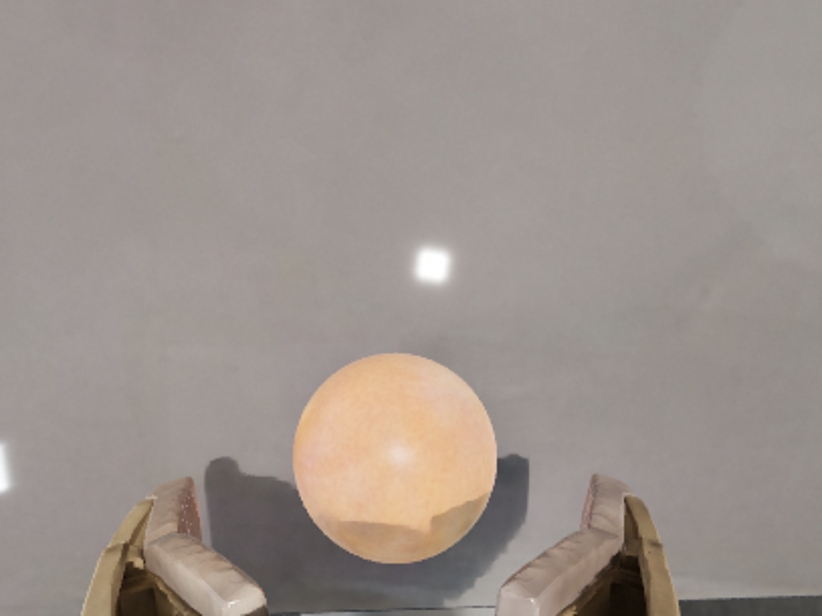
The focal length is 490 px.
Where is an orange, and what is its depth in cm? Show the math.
Pixel: (413, 419)
Edges: (394, 353), (394, 562)
Size in pixels = 562 − 353 = 209 px
Actual size ≈ 7.8 cm
Depth = focal length × actual size ÷ size in pixels = 490 × 7.8 ÷ 209 = 18.3 cm
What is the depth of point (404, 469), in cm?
17.0
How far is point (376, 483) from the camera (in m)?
0.170
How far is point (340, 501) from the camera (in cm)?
17.5
